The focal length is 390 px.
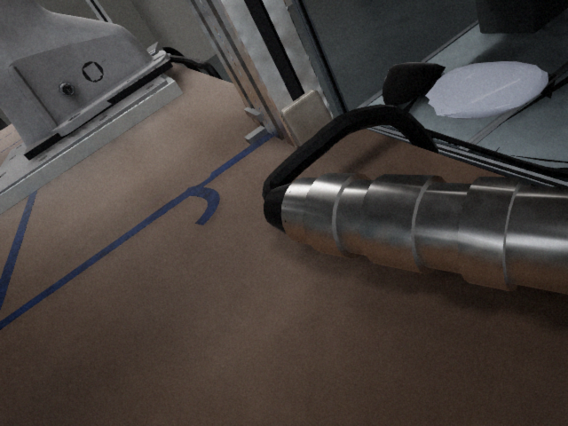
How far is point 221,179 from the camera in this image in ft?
0.776

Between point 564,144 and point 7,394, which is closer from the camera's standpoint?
point 7,394

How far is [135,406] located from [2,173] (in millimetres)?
483

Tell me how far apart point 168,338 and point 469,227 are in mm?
118

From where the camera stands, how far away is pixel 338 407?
0.103m

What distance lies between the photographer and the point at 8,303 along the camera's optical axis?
0.803 feet

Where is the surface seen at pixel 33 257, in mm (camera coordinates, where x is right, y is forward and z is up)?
(-184, 283, -33)

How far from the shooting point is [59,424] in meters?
0.145

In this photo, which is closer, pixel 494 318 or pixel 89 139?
pixel 494 318

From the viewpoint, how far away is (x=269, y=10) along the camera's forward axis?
0.187 meters

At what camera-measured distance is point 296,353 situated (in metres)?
0.121

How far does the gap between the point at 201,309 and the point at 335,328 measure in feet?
0.202

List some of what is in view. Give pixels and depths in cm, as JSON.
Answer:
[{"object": "black cable", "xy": [272, 181], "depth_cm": 15.9}]

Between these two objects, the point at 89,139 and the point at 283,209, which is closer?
the point at 283,209

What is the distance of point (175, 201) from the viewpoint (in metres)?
0.242

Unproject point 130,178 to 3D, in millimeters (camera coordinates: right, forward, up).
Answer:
(-124, 314, 28)

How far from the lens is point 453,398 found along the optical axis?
0.092 meters

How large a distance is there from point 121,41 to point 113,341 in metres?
0.424
